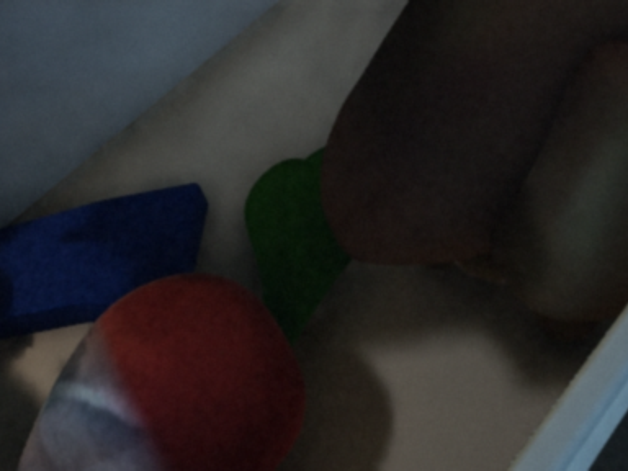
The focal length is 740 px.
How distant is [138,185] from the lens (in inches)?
14.06

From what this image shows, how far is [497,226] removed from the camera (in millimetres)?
210

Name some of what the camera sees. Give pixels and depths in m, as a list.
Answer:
- blue sponge (51, 278): 0.311 m

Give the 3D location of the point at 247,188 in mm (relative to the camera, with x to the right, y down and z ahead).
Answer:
(-30, -21, 341)

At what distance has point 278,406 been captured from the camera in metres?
0.218

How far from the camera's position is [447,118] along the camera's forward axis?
19.7 cm

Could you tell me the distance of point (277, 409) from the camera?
217mm

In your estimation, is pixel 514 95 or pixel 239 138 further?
pixel 239 138

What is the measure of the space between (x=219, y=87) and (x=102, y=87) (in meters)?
0.061

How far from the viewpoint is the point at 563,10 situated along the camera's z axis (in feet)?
0.608

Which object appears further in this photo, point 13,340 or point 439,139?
point 13,340

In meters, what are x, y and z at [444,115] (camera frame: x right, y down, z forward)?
(0.035, -0.032, 0.197)

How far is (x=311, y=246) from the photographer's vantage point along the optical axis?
0.289m

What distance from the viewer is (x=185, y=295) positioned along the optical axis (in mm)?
222

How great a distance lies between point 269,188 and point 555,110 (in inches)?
6.15

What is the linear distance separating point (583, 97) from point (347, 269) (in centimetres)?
13.8

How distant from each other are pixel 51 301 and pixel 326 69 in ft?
0.580

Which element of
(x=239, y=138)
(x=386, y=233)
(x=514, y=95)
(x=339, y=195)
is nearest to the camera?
(x=514, y=95)
